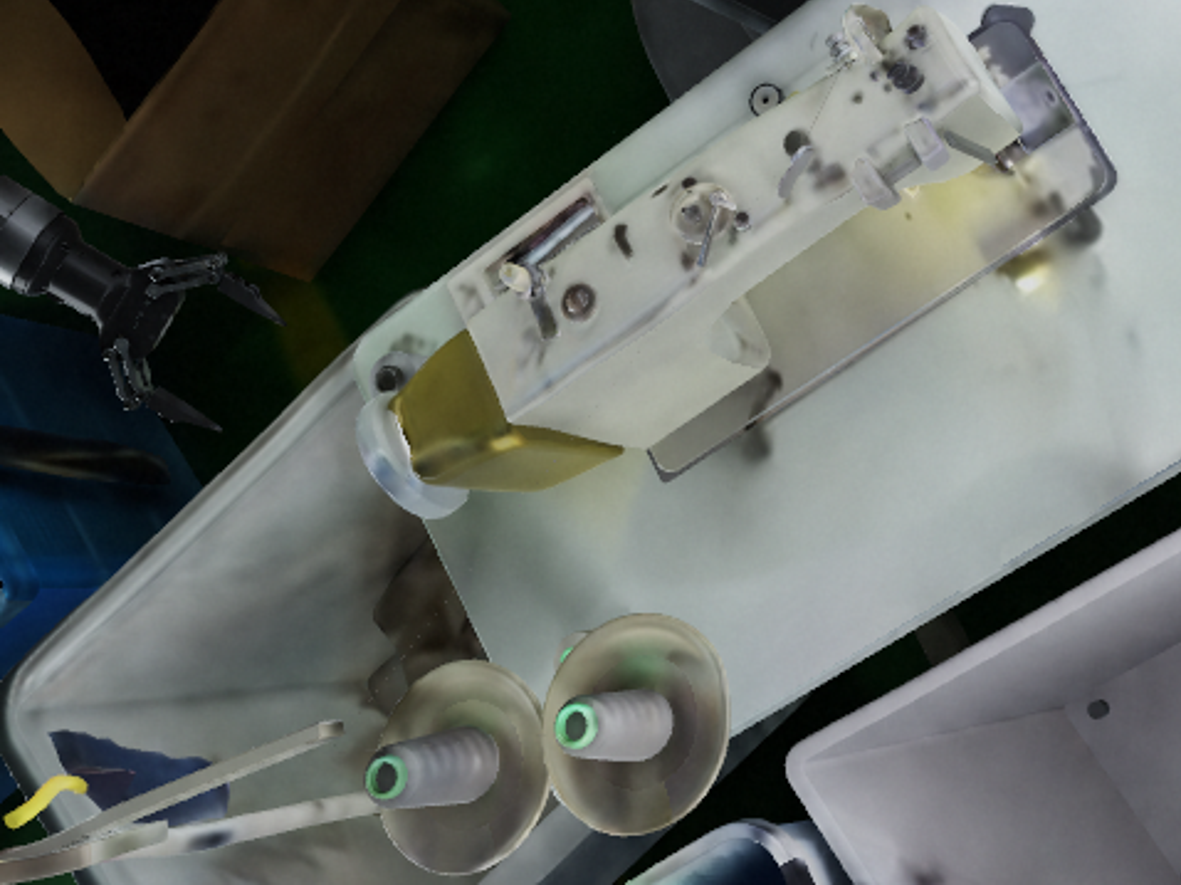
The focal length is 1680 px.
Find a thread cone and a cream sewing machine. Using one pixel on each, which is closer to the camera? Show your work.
Thread cone: at (455, 765), depth ≈ 116.4 cm
Cream sewing machine: at (868, 228), depth ≈ 145.3 cm
Compare the depths: 116.4 < 145.3
Closer to the camera: thread cone
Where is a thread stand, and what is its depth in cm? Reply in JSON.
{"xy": [660, 648], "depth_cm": 117.8}
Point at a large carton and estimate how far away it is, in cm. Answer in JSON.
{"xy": [166, 184], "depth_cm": 225.6}
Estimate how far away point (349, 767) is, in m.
2.389
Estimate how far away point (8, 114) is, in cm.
220.9
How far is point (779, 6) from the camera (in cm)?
186.5
